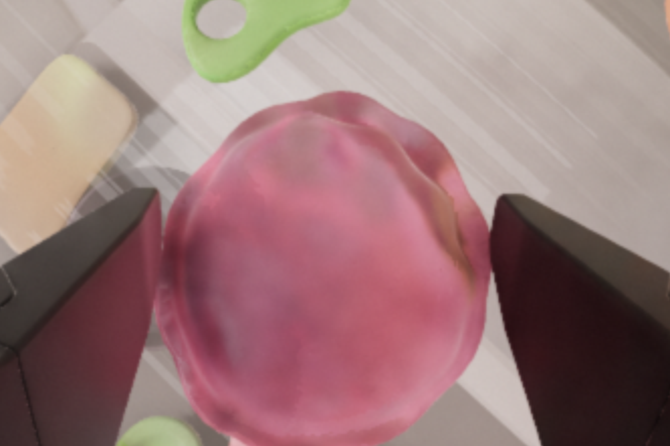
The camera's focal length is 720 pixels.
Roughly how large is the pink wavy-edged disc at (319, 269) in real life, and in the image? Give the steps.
Real size ≈ 5.6 cm
Edges: (256, 113), (389, 439)
Apparent size = √((389 − 256)² + (439 − 113)²) = 352 px
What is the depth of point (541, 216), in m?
0.094
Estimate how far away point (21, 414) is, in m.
0.060
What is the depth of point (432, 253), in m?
0.099
